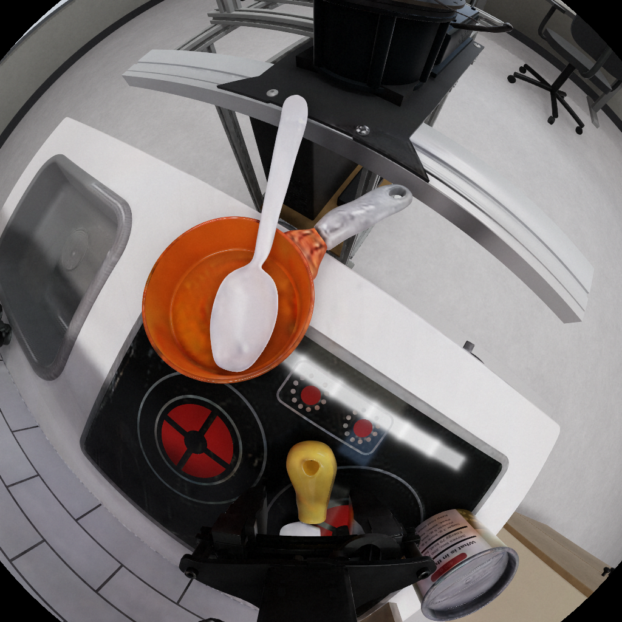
jaw alignment to the point at 97,144:
left by 226 millimeters, up by 294 millimeters
claw tip to the point at 313,149 distance:
440 millimeters
approach-axis distance from the jaw tips to the point at 178,398:
12 millimeters
the point at 178,398 height off gripper centerline, wrist view:
up by 58 millimeters
the point at 178,398 lateral displacement from the gripper axis:
left by 80 millimeters
